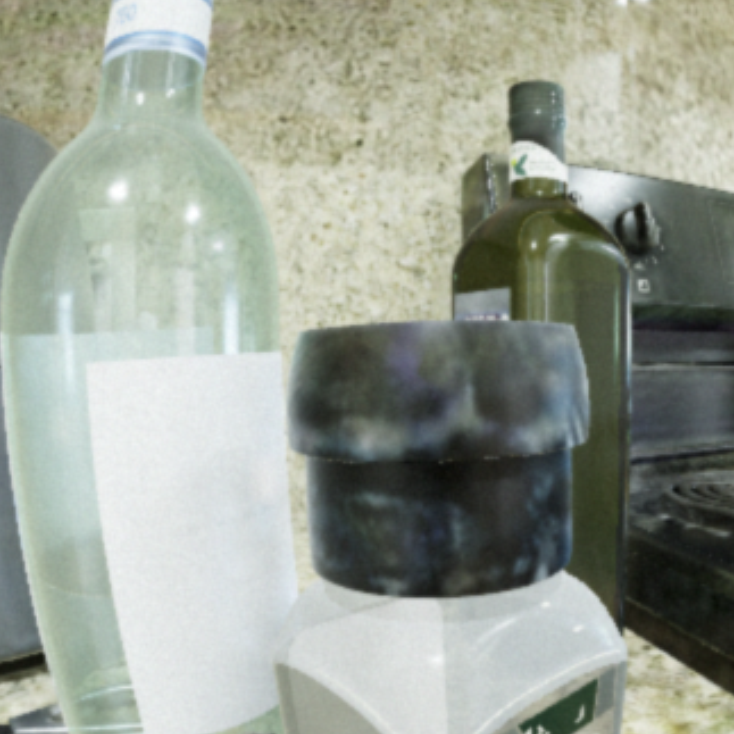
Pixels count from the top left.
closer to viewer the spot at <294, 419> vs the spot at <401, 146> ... the spot at <294, 419>
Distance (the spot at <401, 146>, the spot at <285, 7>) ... 18 centimeters
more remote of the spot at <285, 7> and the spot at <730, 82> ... the spot at <730, 82>
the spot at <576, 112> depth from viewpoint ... 64 centimeters
